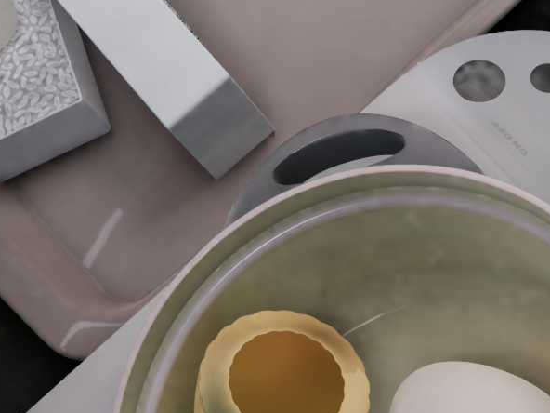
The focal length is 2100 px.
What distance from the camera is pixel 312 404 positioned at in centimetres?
44.1

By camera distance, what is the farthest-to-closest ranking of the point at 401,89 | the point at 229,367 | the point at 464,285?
the point at 401,89, the point at 464,285, the point at 229,367

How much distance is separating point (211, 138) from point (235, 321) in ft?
0.33

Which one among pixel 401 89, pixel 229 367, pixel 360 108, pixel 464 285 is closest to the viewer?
pixel 229 367

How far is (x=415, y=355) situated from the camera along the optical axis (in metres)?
0.48

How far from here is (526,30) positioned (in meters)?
0.52

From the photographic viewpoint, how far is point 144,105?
570mm

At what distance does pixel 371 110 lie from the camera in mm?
513

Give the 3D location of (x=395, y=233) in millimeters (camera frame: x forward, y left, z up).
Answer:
(463, -27, -6)

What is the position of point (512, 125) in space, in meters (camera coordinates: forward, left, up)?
(0.503, -0.057, 0.020)

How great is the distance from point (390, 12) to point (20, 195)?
0.369ft

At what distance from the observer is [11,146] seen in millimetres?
559

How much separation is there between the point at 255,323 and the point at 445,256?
0.05 meters

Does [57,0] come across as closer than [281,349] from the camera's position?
No

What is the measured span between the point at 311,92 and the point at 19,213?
8.6 cm

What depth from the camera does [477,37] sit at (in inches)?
20.40

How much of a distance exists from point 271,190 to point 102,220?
0.11 m

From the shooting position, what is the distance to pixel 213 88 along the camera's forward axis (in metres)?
0.52

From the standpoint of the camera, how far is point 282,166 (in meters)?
0.46

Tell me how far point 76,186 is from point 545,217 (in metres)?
0.18

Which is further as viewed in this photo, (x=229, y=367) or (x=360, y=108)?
(x=360, y=108)

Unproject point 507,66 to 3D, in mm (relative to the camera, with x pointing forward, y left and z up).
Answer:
(513, -57, 34)

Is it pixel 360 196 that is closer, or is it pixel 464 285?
pixel 360 196
